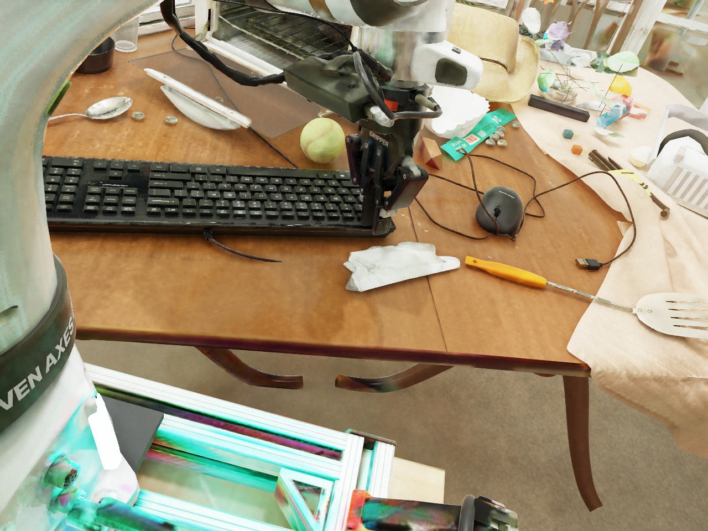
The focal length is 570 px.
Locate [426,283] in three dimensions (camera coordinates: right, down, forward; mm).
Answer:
(86, 22, 680)

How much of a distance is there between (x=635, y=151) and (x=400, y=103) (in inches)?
24.97

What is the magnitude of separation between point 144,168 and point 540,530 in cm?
117.6

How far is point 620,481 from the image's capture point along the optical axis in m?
1.458

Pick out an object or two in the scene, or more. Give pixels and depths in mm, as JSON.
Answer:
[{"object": "white crumpled cloth", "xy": [423, 259], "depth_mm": 702}, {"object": "paper flowers", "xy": [552, 35], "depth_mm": 1251}, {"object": "orange-handled spatula", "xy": [660, 322], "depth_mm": 691}]

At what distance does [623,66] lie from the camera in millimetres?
1132

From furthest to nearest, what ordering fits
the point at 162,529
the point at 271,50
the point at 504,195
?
the point at 271,50 > the point at 504,195 > the point at 162,529

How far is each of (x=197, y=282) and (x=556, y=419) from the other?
1268 millimetres

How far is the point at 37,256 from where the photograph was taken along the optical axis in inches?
9.48

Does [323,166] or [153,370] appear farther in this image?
[153,370]

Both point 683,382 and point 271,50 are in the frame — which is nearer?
point 683,382

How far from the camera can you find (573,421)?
1.358 meters

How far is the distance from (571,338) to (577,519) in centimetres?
91.4

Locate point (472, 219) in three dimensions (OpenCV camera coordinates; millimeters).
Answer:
(167, -64, 800)

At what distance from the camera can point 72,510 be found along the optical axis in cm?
29.8

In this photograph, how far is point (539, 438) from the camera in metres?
1.504

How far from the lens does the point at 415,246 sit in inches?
28.41

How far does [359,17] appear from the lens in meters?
0.465
